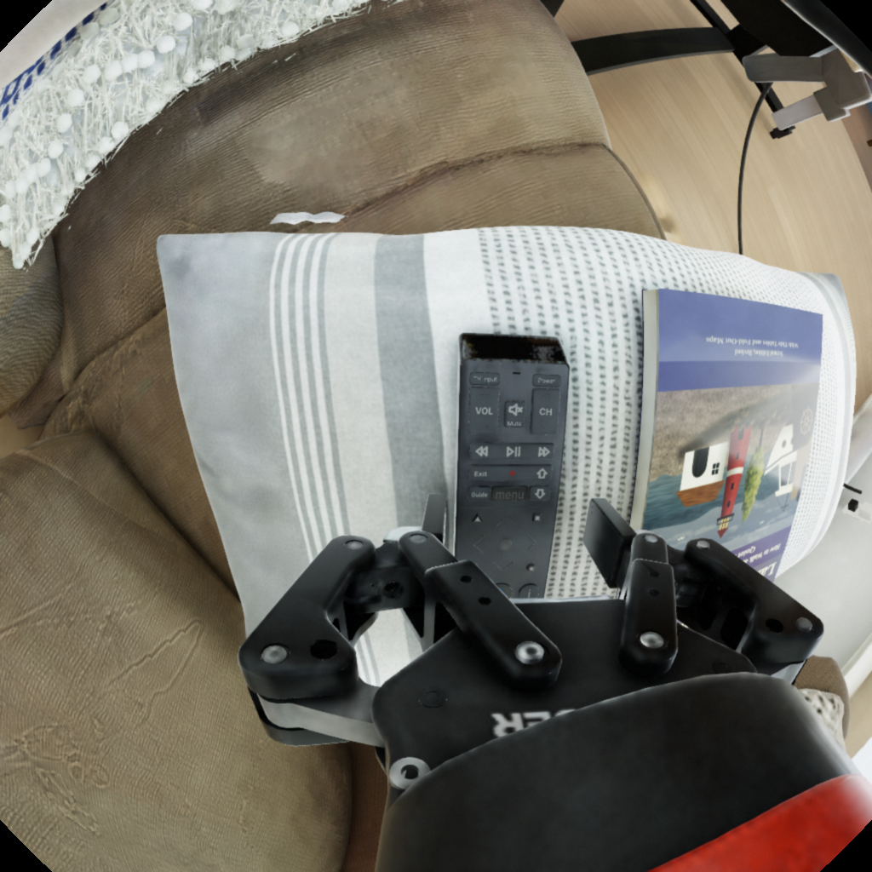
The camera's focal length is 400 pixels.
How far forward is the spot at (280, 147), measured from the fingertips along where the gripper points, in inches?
5.8
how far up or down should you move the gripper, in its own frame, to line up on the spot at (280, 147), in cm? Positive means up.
24.5
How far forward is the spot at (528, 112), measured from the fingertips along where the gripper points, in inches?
6.7
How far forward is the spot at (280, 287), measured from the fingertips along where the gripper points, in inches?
0.9
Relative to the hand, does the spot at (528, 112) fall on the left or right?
right
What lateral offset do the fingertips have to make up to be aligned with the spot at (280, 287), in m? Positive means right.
-0.108
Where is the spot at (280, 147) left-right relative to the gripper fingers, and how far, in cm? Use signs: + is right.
-17.0
